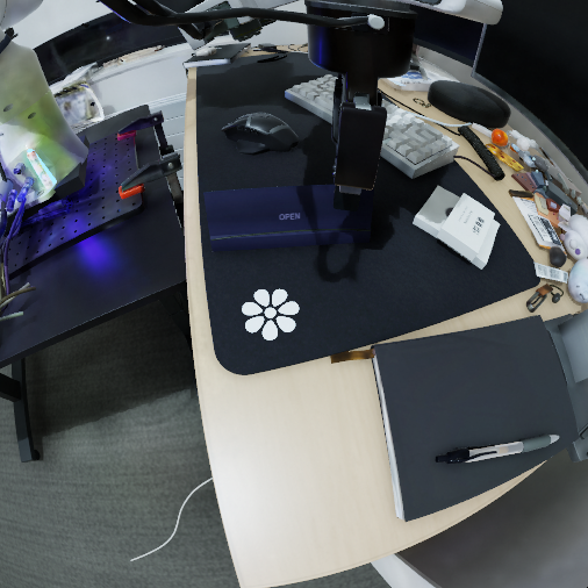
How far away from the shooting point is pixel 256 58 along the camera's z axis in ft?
2.190

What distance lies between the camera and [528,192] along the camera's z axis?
0.372 meters

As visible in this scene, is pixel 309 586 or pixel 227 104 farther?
pixel 309 586

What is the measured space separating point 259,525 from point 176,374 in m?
0.895

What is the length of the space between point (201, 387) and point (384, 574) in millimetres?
571

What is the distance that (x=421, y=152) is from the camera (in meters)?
0.355

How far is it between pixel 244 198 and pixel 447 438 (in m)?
0.274

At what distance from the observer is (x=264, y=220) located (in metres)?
0.281

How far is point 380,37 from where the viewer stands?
0.411ft

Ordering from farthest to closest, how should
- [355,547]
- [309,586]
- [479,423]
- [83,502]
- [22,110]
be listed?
[83,502] → [309,586] → [22,110] → [479,423] → [355,547]

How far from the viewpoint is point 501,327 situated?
24.5 centimetres

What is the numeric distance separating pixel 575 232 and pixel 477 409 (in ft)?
1.082

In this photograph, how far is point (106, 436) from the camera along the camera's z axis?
0.835 meters

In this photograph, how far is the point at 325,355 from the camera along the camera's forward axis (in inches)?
9.62

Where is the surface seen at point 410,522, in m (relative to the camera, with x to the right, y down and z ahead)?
(0.095, 0.181, 0.175)

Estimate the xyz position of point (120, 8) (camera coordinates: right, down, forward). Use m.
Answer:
(-0.048, -0.081, 0.045)
